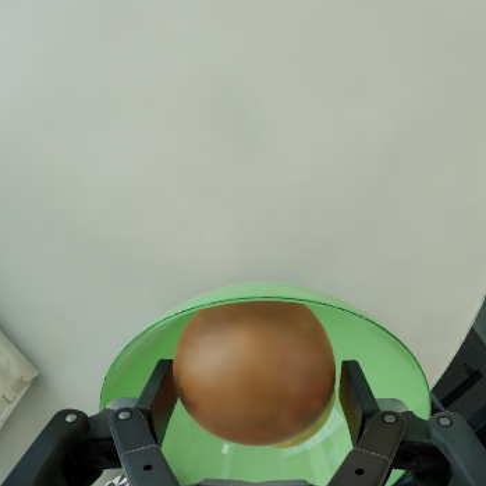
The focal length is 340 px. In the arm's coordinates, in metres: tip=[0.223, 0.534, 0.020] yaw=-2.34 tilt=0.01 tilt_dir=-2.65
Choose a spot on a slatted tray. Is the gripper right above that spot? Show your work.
Slatted tray: pixel (2, 362)
Where the gripper would land: (259, 337)
Gap right in the picture ≈ -0.195 m
Gap up in the picture ≈ -0.041 m
Picture right, in the arm's axes = (cos(yaw), sin(yaw)) = (cos(-2.34), sin(-2.34)) = (-0.696, -0.718)
Picture up, in the arm's axes = (-sin(yaw), cos(yaw)) = (0.718, -0.696)
Move = gap right · picture right + gap up · picture up = -0.195 · (-0.696, -0.718) + (-0.041) · (0.718, -0.696) = (0.106, 0.169) m
Goal = tip + move = (0.223, 0.534) + (0.106, 0.169) = (0.329, 0.703) m
Length of the move = √(0.106² + 0.169²) = 0.199 m
Lined up (within 0.02 m)? 0.199 ≥ 0.02, so no
